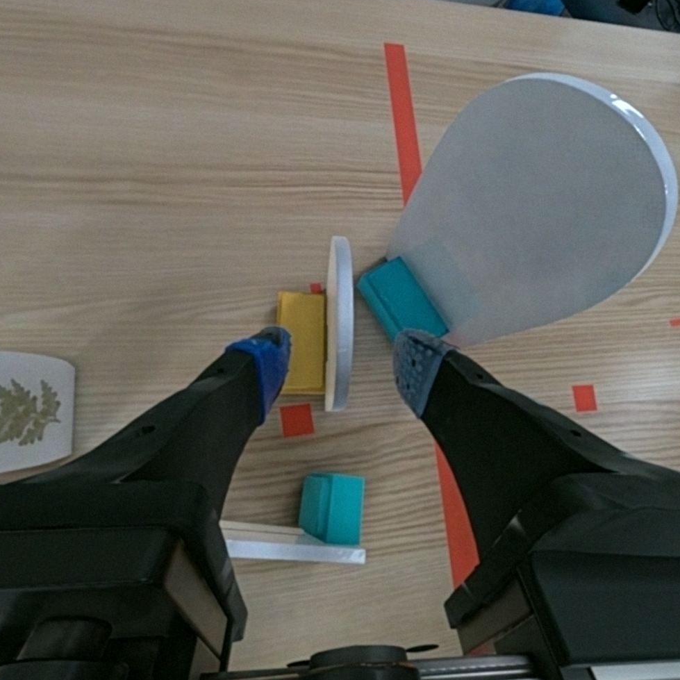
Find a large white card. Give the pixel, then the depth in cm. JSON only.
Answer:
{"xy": [518, 240], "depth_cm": 12.6}

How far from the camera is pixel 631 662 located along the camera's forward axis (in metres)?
0.042

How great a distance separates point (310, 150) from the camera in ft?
0.797

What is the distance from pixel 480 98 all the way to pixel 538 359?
0.190m

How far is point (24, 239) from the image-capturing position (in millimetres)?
197

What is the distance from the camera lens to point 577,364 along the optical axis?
238 millimetres

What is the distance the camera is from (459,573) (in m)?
0.193

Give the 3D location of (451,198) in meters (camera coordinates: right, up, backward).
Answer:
(0.054, 0.068, -0.146)

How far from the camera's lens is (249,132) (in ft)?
0.782

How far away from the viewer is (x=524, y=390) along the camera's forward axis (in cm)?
22.7

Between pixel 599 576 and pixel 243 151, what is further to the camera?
pixel 243 151

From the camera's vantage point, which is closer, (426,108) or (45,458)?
(45,458)

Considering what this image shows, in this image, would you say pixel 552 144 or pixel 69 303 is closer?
pixel 552 144

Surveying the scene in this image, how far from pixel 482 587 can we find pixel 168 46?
0.378m

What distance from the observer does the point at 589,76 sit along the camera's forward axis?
0.311 m

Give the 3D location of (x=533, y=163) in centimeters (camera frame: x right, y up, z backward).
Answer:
(6.7, 6.2, -10.6)

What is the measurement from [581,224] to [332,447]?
6.65 inches

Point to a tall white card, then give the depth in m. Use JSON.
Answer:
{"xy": [331, 515], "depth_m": 0.154}

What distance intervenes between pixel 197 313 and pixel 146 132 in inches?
5.79
